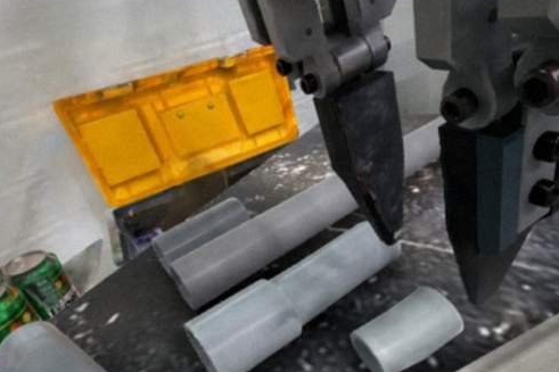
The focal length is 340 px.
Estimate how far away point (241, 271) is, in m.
0.17
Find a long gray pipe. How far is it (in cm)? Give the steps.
Position in the image: (253, 244)
Edge pixels: (251, 219), (275, 259)
Span in pixels = sqrt((275 - 251)^2 + (259 - 219)^2) = 47 px
Actual span: about 2.6 cm
Distance = focal length * actual span / span in pixels = 340 * 2.6 / 47 = 18.8 cm
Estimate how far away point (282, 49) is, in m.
0.09
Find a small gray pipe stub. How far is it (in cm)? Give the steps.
Position in the image: (391, 346)
Edge pixels: (363, 362), (451, 303)
Span in pixels = sqrt((451 - 363)^2 + (362 - 303)^2) = 106 px
Actual span: about 4.0 cm
Distance = focal length * actual span / span in pixels = 340 * 4.0 / 106 = 12.8 cm
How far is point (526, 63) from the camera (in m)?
0.04
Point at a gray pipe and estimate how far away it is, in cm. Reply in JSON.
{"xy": [228, 324], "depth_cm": 12.8}
